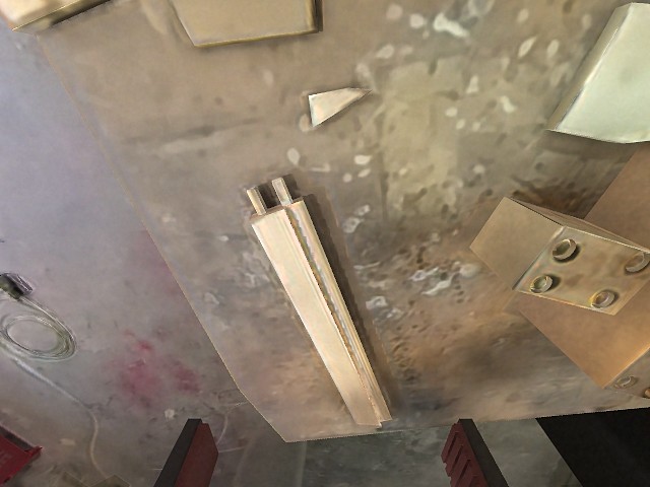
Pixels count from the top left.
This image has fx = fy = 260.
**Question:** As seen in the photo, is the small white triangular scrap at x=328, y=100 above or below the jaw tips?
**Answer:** Above

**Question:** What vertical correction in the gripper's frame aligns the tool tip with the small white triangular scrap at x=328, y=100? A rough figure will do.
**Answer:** Up 5 inches

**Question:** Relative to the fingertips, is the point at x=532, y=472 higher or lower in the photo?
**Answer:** Lower

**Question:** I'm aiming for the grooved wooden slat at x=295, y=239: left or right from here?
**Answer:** Left

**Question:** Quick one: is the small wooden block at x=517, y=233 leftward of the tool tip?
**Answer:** No

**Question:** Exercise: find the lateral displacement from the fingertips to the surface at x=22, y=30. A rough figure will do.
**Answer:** Left 7 inches

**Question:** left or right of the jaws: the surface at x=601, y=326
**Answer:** Right

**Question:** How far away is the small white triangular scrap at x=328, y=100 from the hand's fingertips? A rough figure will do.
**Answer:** 6 inches

